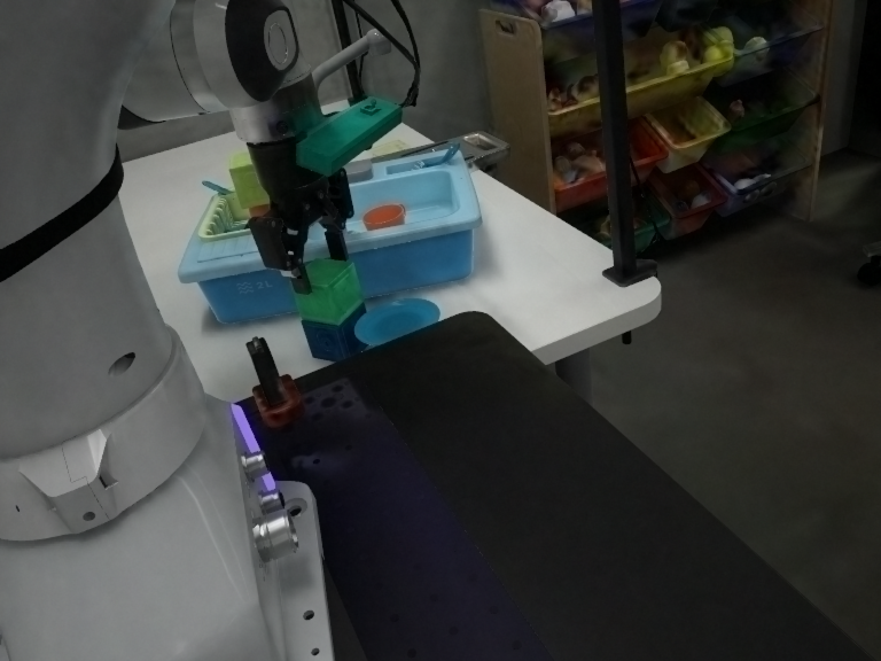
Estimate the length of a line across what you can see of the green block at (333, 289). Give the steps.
Physical size ≈ 7.4 cm
Edge pixels: (295, 300), (358, 283)
Size in pixels = √((358 − 295)² + (300 − 283)²) = 65 px
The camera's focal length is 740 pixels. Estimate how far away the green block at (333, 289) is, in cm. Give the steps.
Distance = focal length × physical size / size in pixels = 740 × 7.4 / 65 = 84.2 cm
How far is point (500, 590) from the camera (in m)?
0.426
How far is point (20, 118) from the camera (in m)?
0.251
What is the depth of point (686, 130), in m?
2.077
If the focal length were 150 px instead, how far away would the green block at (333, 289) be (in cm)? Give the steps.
Distance = focal length × physical size / size in pixels = 150 × 7.4 / 65 = 17.1 cm
